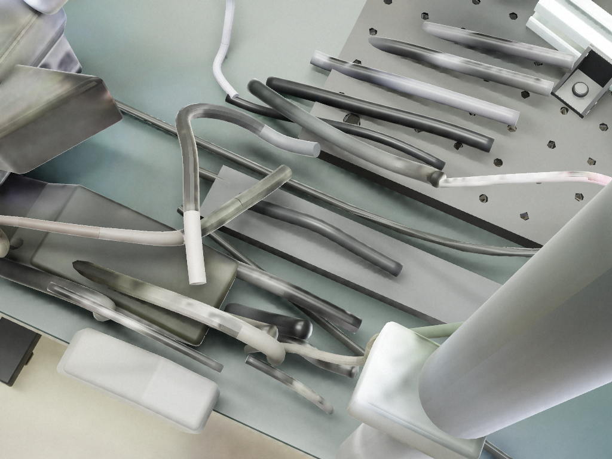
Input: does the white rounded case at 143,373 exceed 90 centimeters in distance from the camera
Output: no
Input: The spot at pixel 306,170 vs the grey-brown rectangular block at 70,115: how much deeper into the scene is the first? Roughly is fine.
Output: 10 centimeters
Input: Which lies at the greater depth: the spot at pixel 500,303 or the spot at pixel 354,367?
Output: the spot at pixel 354,367
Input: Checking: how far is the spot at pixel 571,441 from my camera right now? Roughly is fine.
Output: 45 centimeters
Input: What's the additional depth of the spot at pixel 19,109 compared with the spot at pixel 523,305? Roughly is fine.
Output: 24 centimeters
